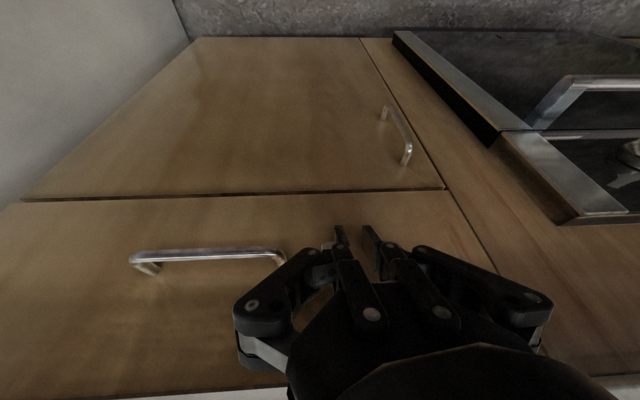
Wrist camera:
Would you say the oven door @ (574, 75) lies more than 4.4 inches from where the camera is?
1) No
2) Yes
2
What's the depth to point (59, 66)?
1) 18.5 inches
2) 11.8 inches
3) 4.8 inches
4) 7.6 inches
2
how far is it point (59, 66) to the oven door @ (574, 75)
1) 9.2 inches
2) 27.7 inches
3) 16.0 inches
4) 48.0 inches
2
